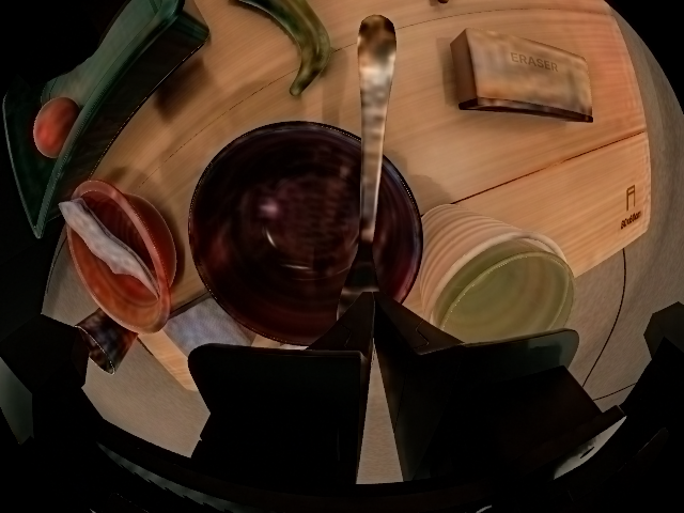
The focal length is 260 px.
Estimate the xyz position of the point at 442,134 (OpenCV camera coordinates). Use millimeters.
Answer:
(78, -95, 173)

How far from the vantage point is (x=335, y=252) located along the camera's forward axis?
212mm

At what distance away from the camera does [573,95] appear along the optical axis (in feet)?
0.37

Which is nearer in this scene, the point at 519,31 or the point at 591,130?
the point at 519,31

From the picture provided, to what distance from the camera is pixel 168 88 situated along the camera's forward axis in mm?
162

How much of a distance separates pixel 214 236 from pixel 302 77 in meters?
0.13

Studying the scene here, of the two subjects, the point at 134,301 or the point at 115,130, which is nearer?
the point at 115,130

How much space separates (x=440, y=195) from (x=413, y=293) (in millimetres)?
95

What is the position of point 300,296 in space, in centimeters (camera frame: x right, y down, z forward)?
(-3.4, 3.3, 20.6)

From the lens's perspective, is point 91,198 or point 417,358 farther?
point 91,198

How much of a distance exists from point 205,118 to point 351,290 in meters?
0.18

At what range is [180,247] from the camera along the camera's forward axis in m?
0.23

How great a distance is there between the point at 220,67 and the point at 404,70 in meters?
0.15

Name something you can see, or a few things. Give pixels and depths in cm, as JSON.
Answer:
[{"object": "white cloth", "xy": [115, 255], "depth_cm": 19.8}, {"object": "metal utensil", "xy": [381, 30], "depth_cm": 9.0}, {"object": "block eraser", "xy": [528, 88], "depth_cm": 11.9}, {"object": "curved green vegetable", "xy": [307, 19], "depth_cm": 12.3}]

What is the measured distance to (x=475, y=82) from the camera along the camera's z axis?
4.93 inches

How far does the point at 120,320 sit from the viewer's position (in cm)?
20.2

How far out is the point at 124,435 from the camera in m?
0.03

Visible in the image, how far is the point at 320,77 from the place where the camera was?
161 mm
